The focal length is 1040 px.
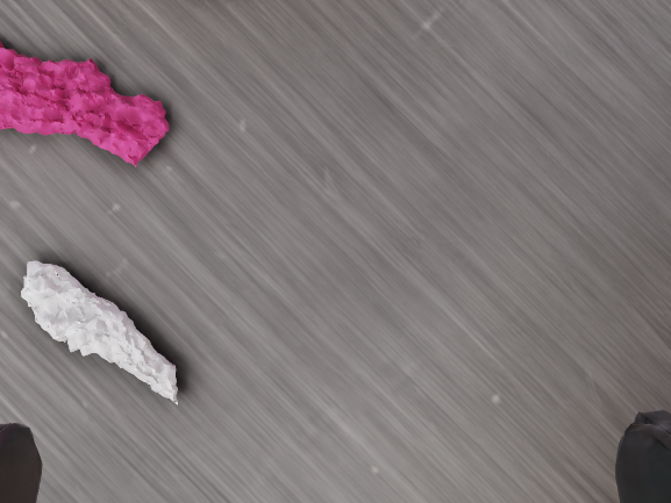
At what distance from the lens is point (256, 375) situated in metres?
0.431

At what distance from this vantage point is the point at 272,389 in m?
0.431

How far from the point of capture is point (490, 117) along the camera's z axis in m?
0.439

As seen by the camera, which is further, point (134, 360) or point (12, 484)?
point (134, 360)

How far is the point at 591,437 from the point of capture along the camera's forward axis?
43.2 cm

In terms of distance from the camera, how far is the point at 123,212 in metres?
0.433

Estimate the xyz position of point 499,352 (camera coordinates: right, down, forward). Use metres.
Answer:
(0.068, 0.042, 0.433)

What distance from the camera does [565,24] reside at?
1.449 feet

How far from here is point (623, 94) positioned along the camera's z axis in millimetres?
440

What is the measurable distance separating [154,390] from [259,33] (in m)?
0.156

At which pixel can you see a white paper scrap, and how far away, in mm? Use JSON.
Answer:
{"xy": [80, 314], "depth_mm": 418}

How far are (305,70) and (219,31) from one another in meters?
0.040

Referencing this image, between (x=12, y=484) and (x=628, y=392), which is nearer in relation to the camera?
(x=12, y=484)

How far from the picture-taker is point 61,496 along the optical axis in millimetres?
426

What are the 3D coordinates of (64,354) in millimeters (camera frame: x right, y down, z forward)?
(-113, 43, 429)

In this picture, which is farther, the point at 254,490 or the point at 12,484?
the point at 254,490

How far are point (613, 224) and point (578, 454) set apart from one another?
9.6 centimetres

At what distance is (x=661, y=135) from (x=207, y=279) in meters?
0.199
